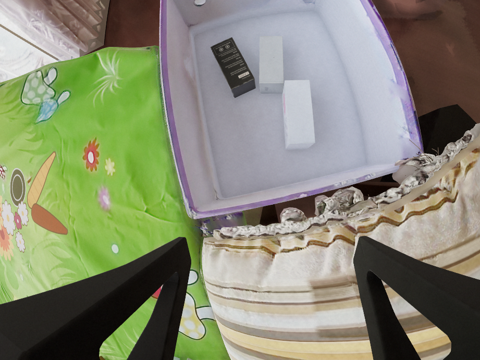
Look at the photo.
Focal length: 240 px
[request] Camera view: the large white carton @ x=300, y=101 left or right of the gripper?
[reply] Should be right.
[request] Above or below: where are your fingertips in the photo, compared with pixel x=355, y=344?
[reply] The fingertips appear above pixel x=355, y=344 in the photo.
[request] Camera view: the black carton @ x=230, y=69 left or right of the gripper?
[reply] Should be left.
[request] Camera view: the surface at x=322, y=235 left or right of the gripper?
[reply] Should be right.
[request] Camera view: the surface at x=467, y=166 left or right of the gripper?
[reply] Should be right.
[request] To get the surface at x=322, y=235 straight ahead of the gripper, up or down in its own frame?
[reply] Move the gripper down.
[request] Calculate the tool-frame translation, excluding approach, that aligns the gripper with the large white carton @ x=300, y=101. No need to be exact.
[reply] It's 0.04 m right and 0.03 m up.
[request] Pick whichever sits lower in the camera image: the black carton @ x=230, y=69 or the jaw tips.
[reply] The jaw tips are lower in the camera image.
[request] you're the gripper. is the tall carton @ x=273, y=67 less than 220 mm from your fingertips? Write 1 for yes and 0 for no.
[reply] 0
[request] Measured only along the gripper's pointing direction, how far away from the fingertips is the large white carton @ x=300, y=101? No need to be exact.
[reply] Looks like 0.23 m.
